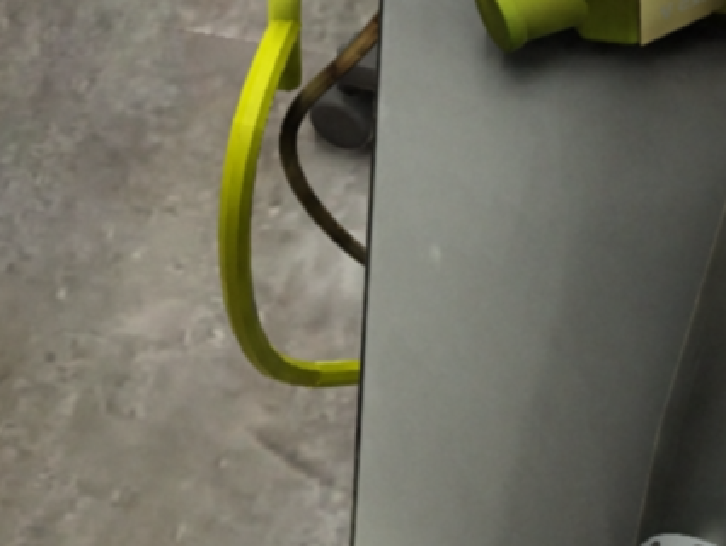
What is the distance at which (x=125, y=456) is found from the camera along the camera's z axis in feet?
4.230

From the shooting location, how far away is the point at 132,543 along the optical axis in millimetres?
1248

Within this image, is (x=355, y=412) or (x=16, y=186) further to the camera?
(x=16, y=186)

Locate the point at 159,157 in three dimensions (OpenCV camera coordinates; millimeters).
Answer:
(-162, -92, 1456)

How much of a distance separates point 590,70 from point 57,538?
0.829 m

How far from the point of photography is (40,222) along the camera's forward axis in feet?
4.643

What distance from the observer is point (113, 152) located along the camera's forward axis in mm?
1459

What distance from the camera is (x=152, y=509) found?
1264 mm

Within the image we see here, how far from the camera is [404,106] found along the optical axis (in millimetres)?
495

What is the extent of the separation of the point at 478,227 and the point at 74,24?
3.699 feet

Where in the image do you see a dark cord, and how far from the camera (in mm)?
[290, 151], 599 mm

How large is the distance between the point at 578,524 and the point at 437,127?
0.124m

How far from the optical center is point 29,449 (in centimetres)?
129.2

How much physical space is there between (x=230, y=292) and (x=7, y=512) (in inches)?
27.76

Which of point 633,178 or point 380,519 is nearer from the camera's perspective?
point 380,519

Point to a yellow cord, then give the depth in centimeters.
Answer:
[232, 256], 58.4 centimeters

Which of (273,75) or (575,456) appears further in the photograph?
(273,75)

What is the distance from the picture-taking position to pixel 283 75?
1.968ft

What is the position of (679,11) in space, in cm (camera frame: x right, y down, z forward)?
(8.6, -7.1, 49.4)
